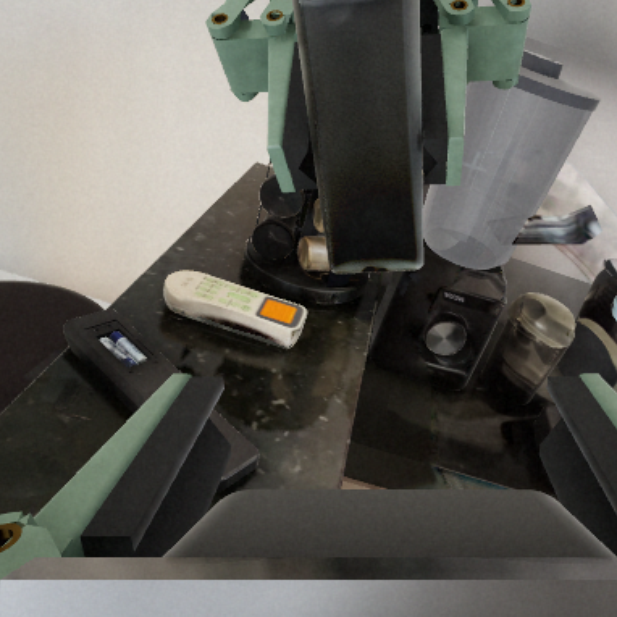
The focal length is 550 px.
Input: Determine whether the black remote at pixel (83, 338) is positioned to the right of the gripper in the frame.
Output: Nope
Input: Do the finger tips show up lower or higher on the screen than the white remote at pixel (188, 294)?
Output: Lower
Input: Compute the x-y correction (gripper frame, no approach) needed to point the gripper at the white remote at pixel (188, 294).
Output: Left by 19.4 cm and down by 11.1 cm
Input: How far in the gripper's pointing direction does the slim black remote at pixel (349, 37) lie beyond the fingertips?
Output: About 3.6 cm
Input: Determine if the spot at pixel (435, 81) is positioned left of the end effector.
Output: Nope
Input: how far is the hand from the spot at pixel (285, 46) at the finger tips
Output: About 12.7 cm
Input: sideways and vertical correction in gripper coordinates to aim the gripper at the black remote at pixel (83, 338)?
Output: Left by 25.4 cm and down by 11.9 cm
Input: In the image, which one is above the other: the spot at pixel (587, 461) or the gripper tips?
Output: The gripper tips
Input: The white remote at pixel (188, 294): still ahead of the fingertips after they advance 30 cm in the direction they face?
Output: Yep
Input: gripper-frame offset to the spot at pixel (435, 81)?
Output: Right by 1.6 cm, up by 7.6 cm and forward by 6.7 cm
